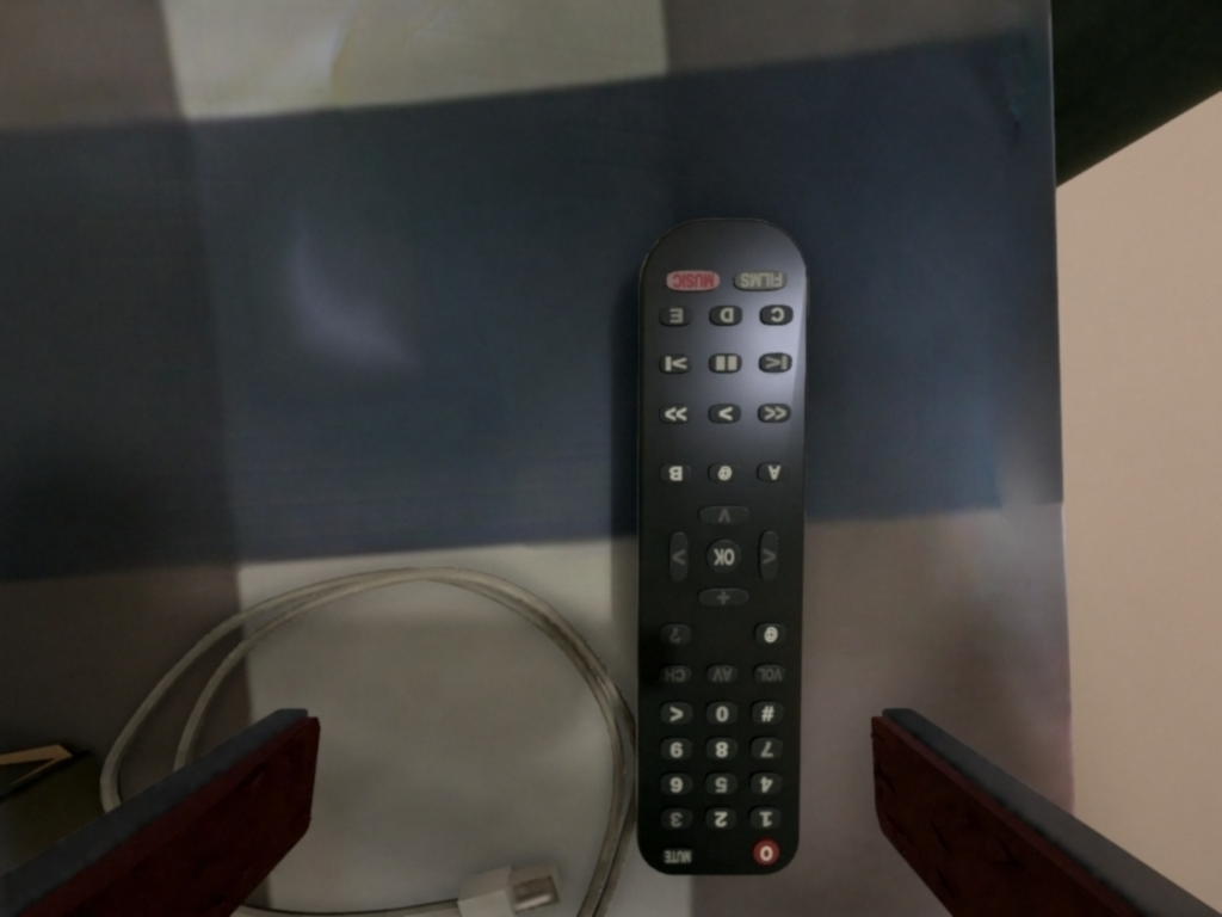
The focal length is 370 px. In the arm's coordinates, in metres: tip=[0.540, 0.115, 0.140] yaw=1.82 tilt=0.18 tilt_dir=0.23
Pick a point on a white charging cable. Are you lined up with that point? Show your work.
White charging cable: at (110, 800)
Going straight down, the gripper lands at: (604, 578)
Error right in the picture ≈ -0.185 m
Error up in the picture ≈ -0.083 m
Picture right, in the arm's axes = (cos(yaw), sin(yaw)) = (cos(1.82), sin(1.82)) = (-0.247, 0.969)
Picture up, in the arm's axes = (-sin(yaw), cos(yaw)) = (-0.969, -0.247)
Move = error right * picture right + error up * picture up = -0.185 * (-0.247, 0.969) + (-0.083) * (-0.969, -0.247) = (0.126, -0.159) m
Goal = tip + move = (0.540, 0.115) + (0.126, -0.159) = (0.666, -0.044) m
Length of the move = sqrt(0.126^2 + (-0.159)^2) = 0.203 m
Lined up (within 0.02 m)? 0.203 >= 0.02, so no
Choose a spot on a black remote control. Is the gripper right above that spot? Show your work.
Black remote control: at (692, 801)
Going straight down, the gripper lands at: (604, 578)
Error right in the picture ≈ 0.028 m
Error up in the picture ≈ -0.067 m
Picture right, in the arm's axes = (cos(yaw), sin(yaw)) = (cos(1.82), sin(1.82)) = (-0.247, 0.969)
Picture up, in the arm's axes = (-sin(yaw), cos(yaw)) = (-0.969, -0.247)
Move = error right * picture right + error up * picture up = 0.028 * (-0.247, 0.969) + (-0.067) * (-0.969, -0.247) = (0.058, 0.044) m
Goal = tip + move = (0.540, 0.115) + (0.058, 0.044) = (0.598, 0.159) m
Length of the move = sqrt(0.058^2 + 0.044^2) = 0.073 m
Lined up (within 0.02 m)? 0.073 >= 0.02, so no
